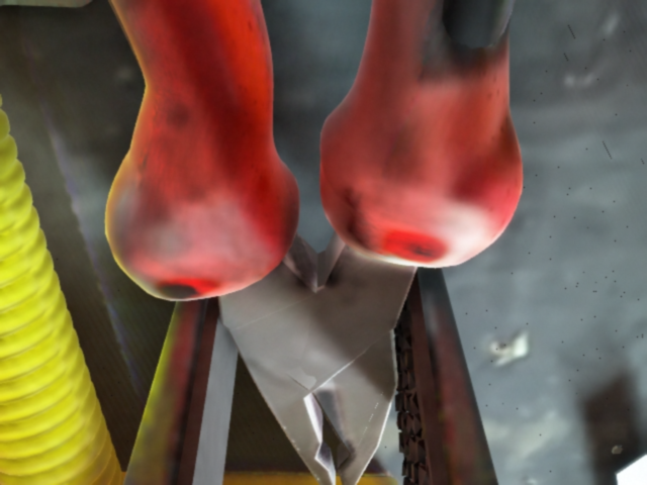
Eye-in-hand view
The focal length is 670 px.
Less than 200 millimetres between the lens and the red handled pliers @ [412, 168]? yes
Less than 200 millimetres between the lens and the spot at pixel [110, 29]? yes
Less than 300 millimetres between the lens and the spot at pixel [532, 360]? yes
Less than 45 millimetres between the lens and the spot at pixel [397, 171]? no
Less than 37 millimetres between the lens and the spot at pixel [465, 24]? no
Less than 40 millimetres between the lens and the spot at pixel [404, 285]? no
